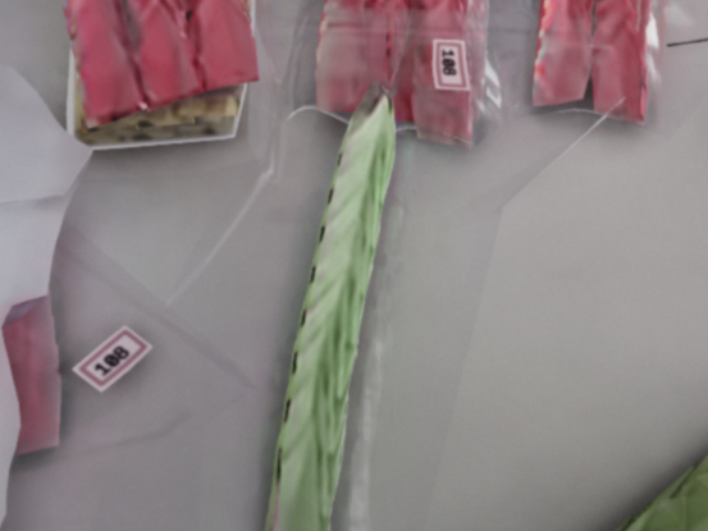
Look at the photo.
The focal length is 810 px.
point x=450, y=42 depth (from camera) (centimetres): 35.1
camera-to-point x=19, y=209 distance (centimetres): 32.6
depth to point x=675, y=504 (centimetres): 27.3
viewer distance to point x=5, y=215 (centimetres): 32.4
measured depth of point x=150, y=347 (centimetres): 32.2
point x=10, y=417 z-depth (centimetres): 29.4
